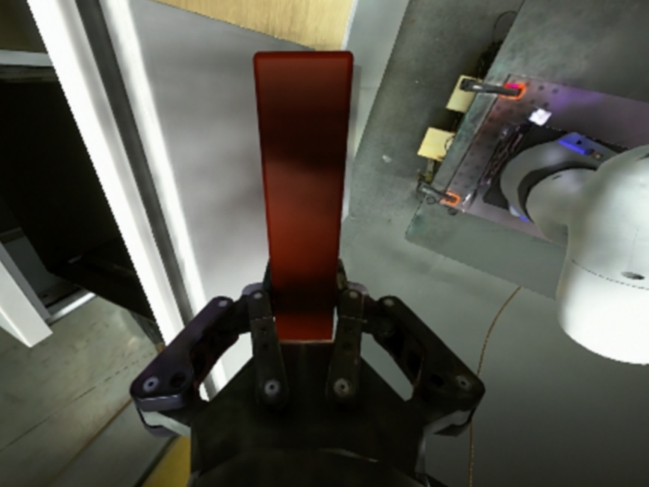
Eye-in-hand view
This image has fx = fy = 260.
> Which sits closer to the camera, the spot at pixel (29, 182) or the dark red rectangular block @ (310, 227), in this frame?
The dark red rectangular block @ (310, 227).
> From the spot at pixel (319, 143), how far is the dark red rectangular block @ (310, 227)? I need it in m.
0.043 m.
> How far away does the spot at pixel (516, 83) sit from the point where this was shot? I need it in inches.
21.6 in.
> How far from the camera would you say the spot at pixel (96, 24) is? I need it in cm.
12.1 cm.
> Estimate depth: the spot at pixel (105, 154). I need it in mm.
129 mm.
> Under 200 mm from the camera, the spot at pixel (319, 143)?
Yes.
